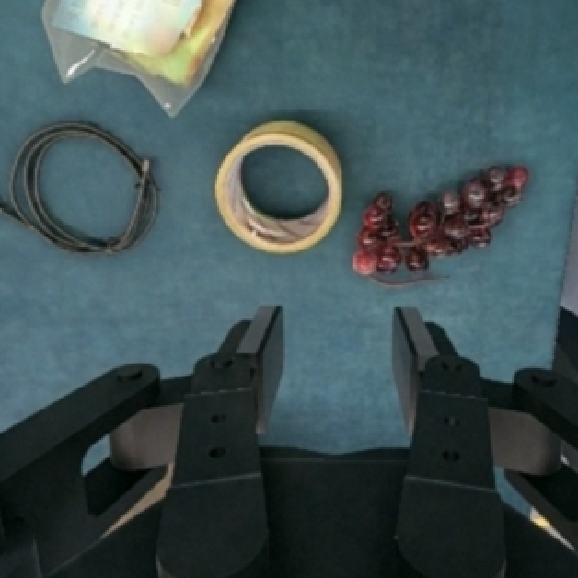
Confirm or deny: the yellow tape located at (238,208) is wider than 7 in. True or false? False.
Can you estimate how far the dark red grapes located at (389,260) is from the yellow tape located at (238,208)? Reply in plain English. That's roughly 4.9 in.
